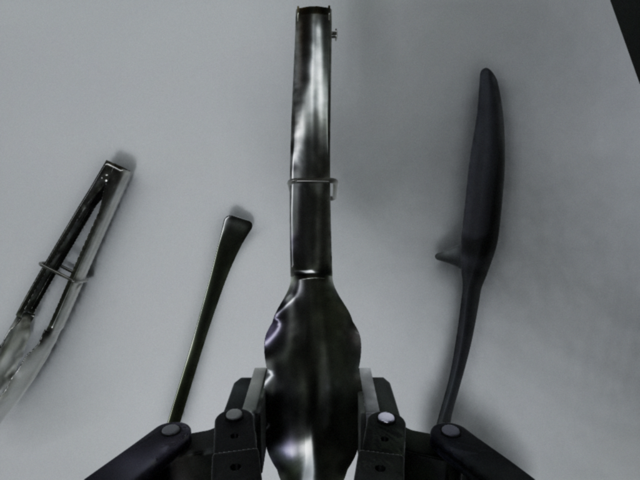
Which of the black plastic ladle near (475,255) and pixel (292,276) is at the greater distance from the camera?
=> the black plastic ladle near (475,255)
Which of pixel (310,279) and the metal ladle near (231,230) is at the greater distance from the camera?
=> the metal ladle near (231,230)
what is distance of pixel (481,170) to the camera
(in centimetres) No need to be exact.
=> roughly 30 centimetres
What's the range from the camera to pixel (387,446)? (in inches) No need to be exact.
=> roughly 5 inches
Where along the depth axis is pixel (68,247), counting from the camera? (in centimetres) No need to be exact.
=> roughly 33 centimetres
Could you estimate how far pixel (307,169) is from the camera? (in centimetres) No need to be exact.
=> roughly 18 centimetres
